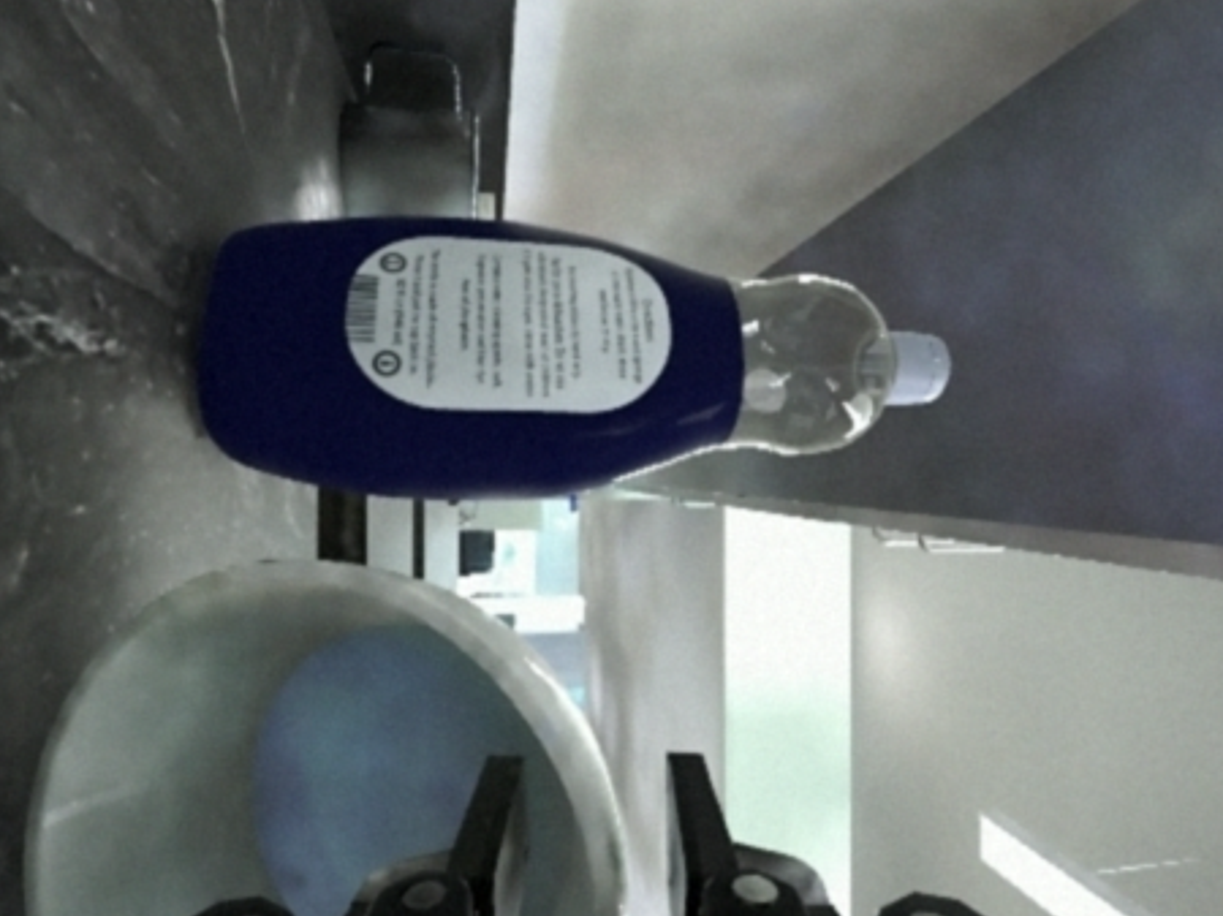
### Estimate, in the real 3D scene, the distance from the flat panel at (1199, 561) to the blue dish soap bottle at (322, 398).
roughly 43.3 cm

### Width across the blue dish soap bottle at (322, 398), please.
roughly 9.9 cm

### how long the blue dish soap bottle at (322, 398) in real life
roughly 23.1 cm

